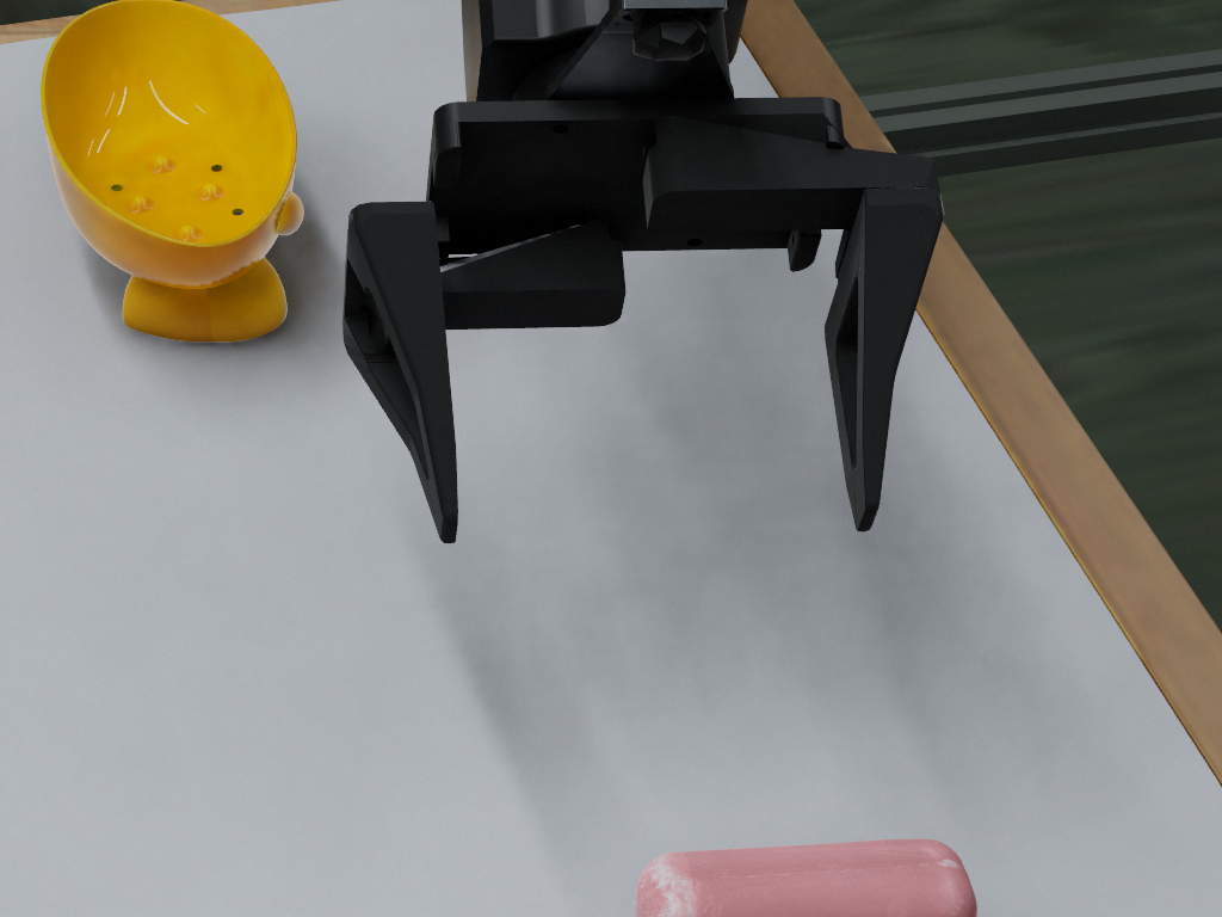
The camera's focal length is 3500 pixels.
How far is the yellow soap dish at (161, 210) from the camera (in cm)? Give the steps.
Physical size ~ 7.1 cm
Edges: (56, 181), (295, 160)
Apparent size = sqrt((295 - 56)**2 + (181 - 160)**2) = 240 px
Distance from the camera = focal length * physical size / apparent size = 3500 * 7.1 / 240 = 103.5 cm
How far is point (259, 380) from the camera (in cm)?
103.7
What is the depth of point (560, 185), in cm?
88.8
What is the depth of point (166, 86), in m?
1.099
